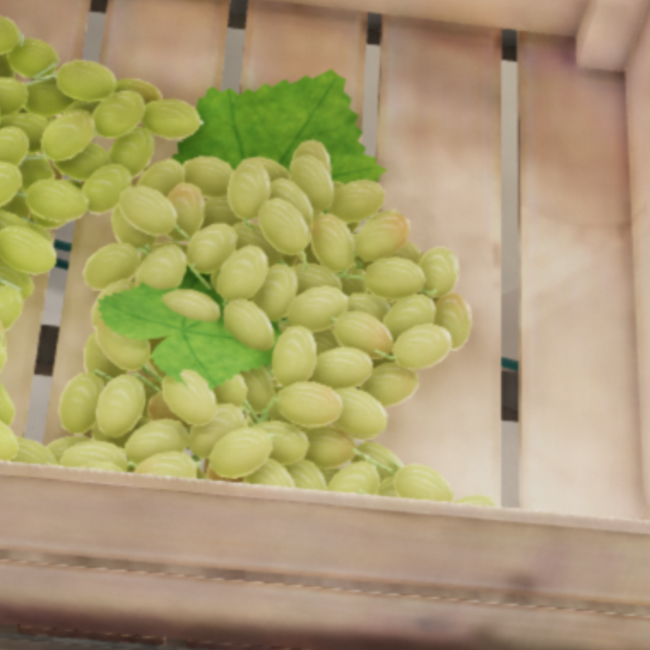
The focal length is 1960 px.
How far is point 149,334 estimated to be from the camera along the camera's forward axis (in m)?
0.840

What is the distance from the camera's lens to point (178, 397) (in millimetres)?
823

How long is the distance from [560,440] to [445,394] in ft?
0.191

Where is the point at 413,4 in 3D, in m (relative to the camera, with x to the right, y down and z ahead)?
(0.047, -0.170, 1.043)

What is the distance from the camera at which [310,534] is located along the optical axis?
756 mm

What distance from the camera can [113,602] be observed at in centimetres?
81.2

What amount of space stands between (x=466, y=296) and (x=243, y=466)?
7.29 inches

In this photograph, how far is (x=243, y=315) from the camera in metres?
0.859

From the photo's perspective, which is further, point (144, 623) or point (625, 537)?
point (144, 623)

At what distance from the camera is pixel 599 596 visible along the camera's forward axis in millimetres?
789

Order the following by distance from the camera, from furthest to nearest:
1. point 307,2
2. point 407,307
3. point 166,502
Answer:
point 307,2, point 407,307, point 166,502

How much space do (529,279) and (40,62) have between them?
0.845ft

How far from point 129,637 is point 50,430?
10.7cm

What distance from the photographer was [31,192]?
0.902 metres

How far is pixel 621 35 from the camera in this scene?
1.023m

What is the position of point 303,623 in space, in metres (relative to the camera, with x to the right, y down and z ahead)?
(-0.009, 0.125, 0.820)

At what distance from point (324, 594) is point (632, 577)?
0.411 ft

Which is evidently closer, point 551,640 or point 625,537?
point 625,537

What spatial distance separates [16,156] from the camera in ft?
2.954

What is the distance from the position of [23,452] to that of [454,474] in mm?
199

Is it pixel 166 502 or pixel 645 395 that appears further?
pixel 645 395

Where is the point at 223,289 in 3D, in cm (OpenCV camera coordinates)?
(-4.5, -1.5, 86.6)

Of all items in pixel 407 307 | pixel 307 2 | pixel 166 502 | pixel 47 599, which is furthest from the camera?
pixel 307 2
